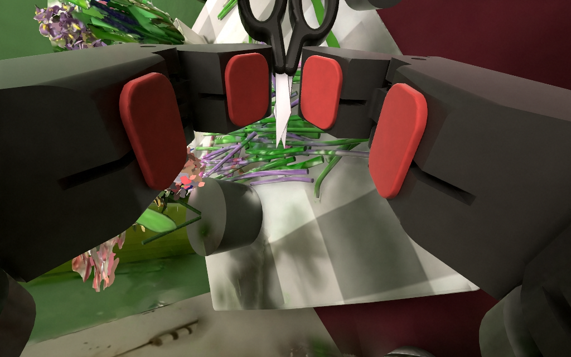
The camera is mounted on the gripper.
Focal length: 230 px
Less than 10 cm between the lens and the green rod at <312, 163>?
no

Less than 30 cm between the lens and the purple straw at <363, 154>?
yes

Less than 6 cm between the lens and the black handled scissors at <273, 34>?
no

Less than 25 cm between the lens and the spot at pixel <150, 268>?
no

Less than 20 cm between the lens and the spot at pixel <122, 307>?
no

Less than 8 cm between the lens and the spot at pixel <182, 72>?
no

